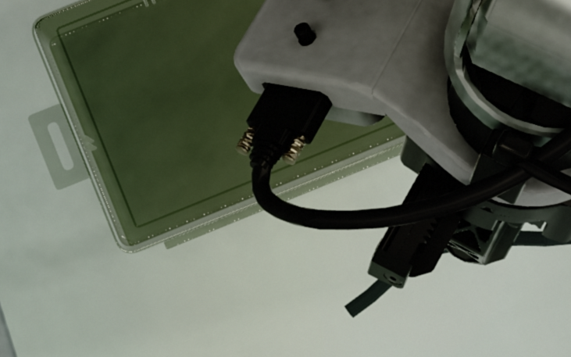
how far apart the surface at (398, 65) and the surface at (305, 277)
Say it as you would aloud. thirty-three centimetres
Of the surface at (398, 65) and the surface at (8, 301), which is a longer way from the camera? the surface at (8, 301)
In this picture, how far from the camera is the surface at (19, 298)? Say it as you would aloud. eighty-seven centimetres
Which one is more distant from the lens: the surface at (308, 78) or the surface at (26, 155)? the surface at (26, 155)
Judge whether the surface at (268, 37) lies more than 20 centimetres away from the camera. Yes or no? yes
Under 200 centimetres from the camera, the surface at (305, 277)? Yes or no? yes
Tell me how far it is between the surface at (308, 78) and the surface at (19, 298). Say it as you would aloud. thirty-five centimetres
